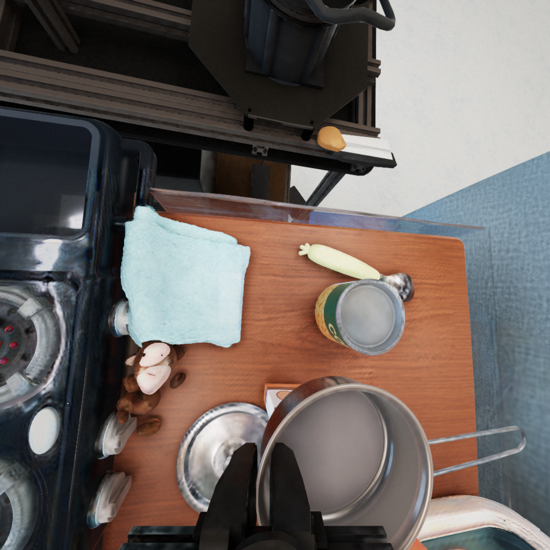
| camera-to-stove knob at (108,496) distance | 17.4 cm |
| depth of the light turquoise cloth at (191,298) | 21.1 cm |
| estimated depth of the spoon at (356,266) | 24.5 cm |
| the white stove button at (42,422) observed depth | 15.9 cm |
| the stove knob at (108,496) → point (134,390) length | 7.5 cm |
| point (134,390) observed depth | 19.1 cm |
